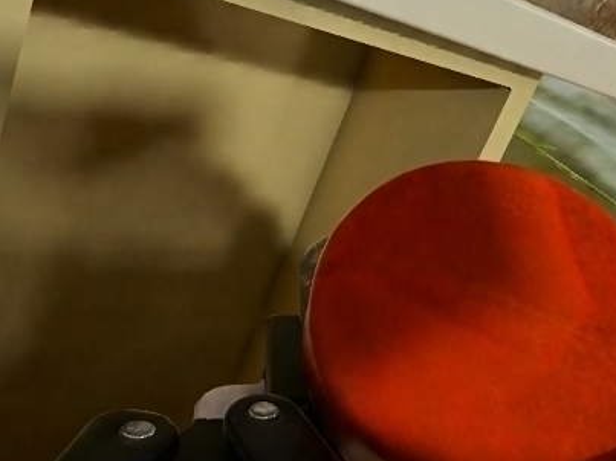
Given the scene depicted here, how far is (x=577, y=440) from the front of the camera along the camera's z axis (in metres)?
0.110

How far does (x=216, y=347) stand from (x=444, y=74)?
0.536 feet

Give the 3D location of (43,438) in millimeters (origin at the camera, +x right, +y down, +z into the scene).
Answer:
(-114, 90, 327)

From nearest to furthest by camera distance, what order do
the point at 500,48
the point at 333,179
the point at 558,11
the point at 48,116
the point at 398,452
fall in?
1. the point at 398,452
2. the point at 500,48
3. the point at 48,116
4. the point at 333,179
5. the point at 558,11

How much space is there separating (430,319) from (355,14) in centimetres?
11.6

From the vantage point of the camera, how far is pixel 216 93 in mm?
285

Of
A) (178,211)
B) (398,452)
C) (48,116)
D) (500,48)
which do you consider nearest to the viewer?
(398,452)

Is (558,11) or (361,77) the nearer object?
(361,77)

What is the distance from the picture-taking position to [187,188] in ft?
0.985

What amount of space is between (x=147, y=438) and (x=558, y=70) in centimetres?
19.2

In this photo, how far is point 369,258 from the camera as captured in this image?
0.396ft

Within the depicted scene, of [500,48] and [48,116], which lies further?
[48,116]

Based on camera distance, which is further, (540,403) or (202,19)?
(202,19)

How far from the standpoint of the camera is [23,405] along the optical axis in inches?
12.31

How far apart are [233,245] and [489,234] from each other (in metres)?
0.213

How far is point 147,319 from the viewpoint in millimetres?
324

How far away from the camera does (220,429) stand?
0.396ft

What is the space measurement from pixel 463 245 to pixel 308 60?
192mm

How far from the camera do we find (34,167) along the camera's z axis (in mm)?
263

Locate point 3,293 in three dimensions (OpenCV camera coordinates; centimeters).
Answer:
(-11.4, 2.4, 28.2)

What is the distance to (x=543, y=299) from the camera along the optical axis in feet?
0.390

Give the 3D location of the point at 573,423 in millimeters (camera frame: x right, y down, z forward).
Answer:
(38, 28, 111)

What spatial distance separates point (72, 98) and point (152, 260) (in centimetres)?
7.9
